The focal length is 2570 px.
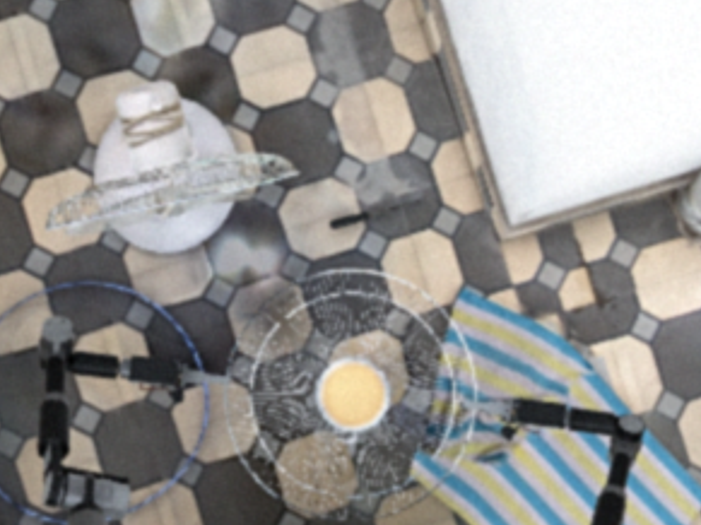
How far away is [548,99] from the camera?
3.926 m

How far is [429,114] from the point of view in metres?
4.822

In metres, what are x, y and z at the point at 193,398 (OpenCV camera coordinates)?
(-0.289, 0.251, 4.753)

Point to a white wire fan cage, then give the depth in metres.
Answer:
(350, 405), 4.456 metres

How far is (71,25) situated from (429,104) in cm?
67.9

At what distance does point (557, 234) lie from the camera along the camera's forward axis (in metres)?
4.817

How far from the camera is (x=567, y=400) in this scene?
15.703ft

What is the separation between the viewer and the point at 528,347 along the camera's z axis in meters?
4.792

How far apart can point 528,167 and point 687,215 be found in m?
0.579

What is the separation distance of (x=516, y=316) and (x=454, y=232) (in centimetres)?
19.7

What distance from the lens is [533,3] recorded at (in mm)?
3808

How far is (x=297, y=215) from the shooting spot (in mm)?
4793

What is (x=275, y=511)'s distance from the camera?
15.567ft

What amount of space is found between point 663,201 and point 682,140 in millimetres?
991

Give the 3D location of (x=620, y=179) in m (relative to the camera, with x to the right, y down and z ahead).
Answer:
(0.455, -0.141, 4.317)
